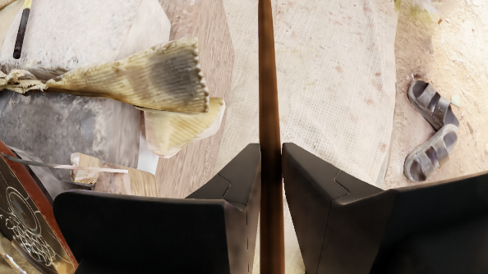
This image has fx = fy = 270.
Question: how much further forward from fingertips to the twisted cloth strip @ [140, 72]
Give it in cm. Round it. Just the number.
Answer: 9

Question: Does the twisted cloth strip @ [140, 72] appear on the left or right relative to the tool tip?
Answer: left

